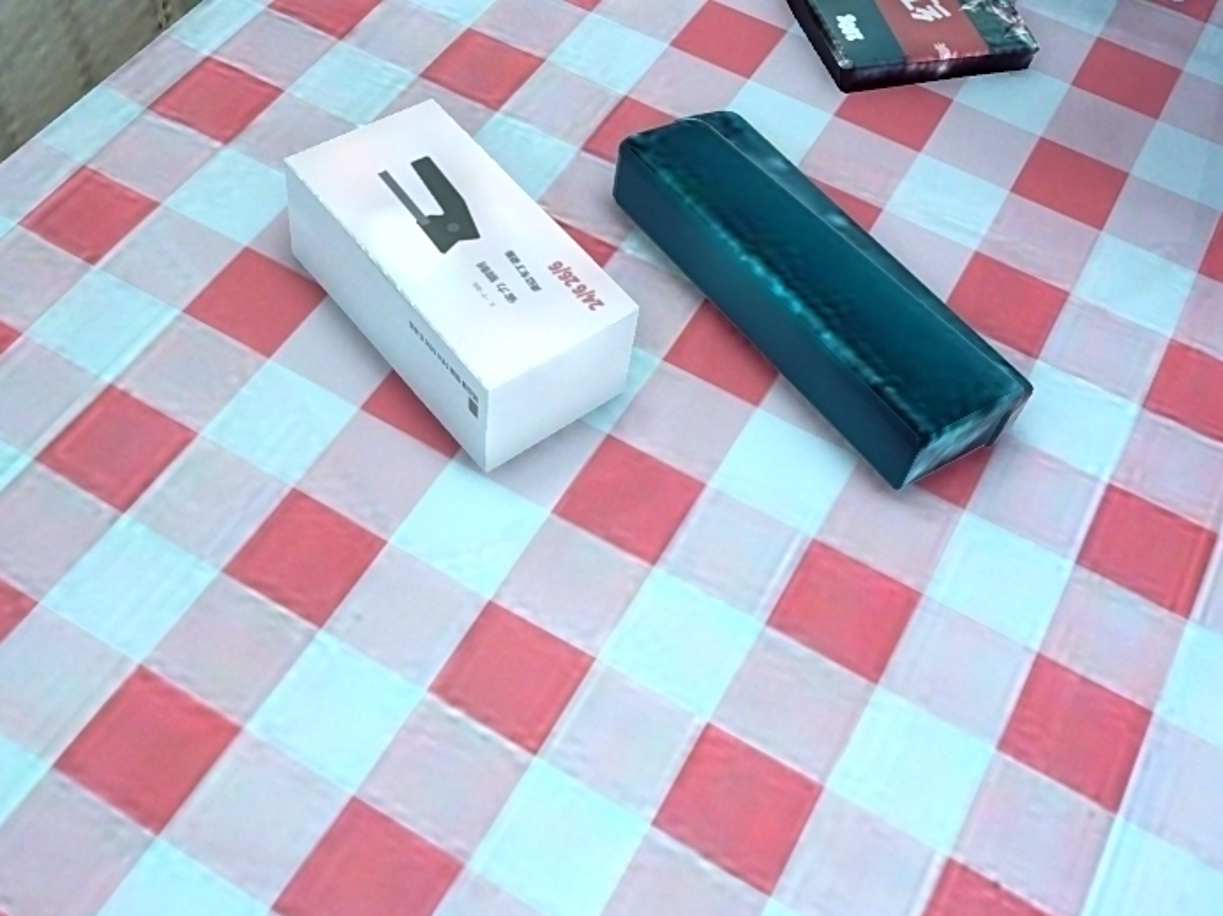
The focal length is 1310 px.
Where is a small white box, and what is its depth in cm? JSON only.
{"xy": [475, 304], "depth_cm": 43.4}
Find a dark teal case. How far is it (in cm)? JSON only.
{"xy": [851, 286], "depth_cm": 46.5}
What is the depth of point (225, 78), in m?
0.556
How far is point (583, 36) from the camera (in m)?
0.584
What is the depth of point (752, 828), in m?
0.392
